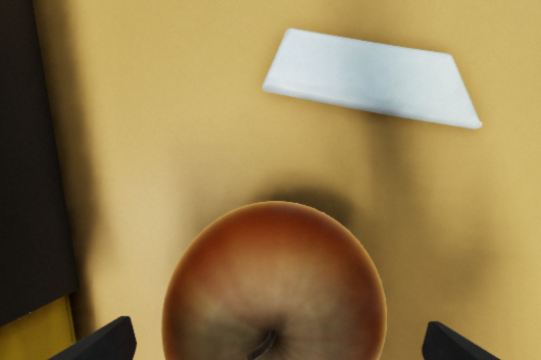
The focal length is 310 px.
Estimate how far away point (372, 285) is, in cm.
9.8
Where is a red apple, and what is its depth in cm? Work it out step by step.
Location: (284, 302)
Opposite edges: (162, 314), (386, 314)
Span in the image = 386 - 162 = 224 px
Real span ≈ 7.0 cm
Depth = focal length * real span / span in the image = 310 * 7.0 / 224 = 9.7 cm
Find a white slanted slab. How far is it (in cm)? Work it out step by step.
Location: (396, 84)
Opposite edges: (273, 60), (467, 92)
Span in the image = sqrt((467 - 273)^2 + (92 - 60)^2) = 197 px
Real span ≈ 8.9 cm
Depth = focal length * real span / span in the image = 310 * 8.9 / 197 = 14.0 cm
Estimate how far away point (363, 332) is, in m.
0.09
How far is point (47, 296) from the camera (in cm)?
13.9
